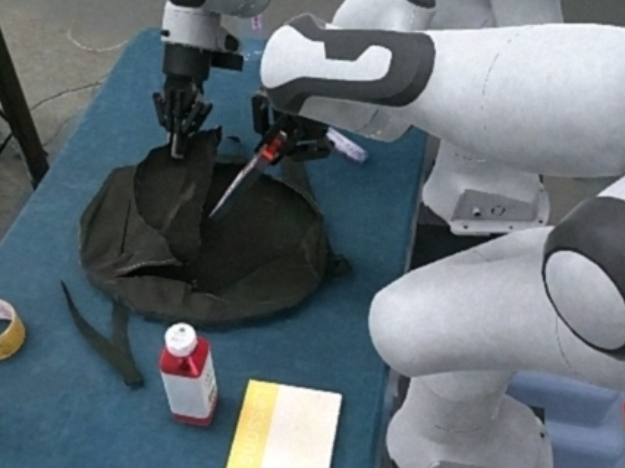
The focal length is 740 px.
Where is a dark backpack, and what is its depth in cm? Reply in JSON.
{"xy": [229, 260], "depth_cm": 128.3}
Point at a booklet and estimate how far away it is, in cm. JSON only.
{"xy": [294, 445], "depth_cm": 104.6}
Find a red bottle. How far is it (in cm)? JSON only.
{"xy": [194, 395], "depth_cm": 100.9}
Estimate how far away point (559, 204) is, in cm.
243.7
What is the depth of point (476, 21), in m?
1.07
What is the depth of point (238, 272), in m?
1.26
